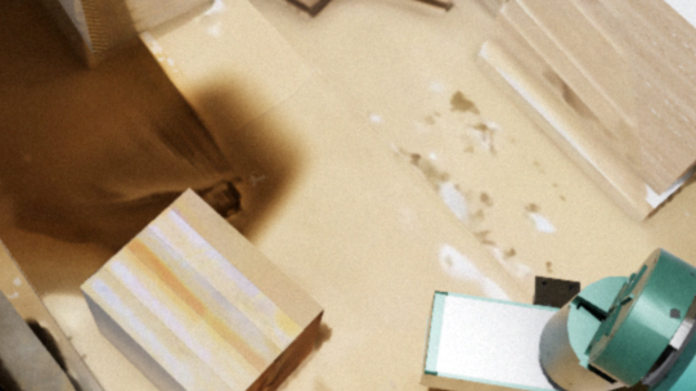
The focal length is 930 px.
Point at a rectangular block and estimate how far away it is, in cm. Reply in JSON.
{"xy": [281, 296], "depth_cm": 58.8}
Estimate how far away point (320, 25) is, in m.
0.846
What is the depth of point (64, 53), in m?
0.771
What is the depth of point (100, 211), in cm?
71.4
